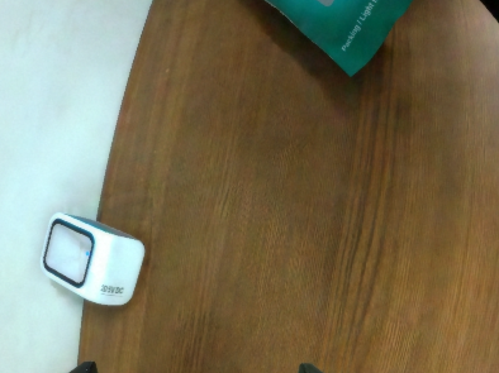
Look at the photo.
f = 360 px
the barcode scanner physical width:
0.094 meters
depth reading for the barcode scanner:
0.464 meters
